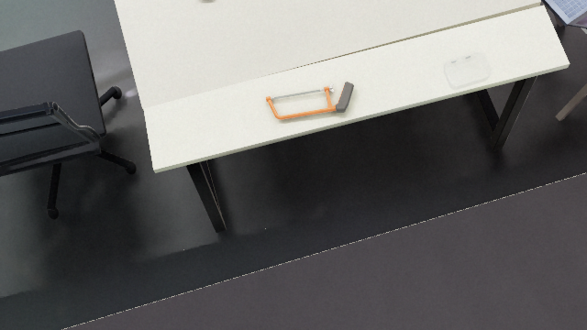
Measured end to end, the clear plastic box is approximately 0.13 meters.
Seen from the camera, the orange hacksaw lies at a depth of 2.33 meters.
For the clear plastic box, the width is 0.09 meters.
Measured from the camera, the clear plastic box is 2.33 meters away.
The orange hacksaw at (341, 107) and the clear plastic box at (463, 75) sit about 0.35 meters from each other.
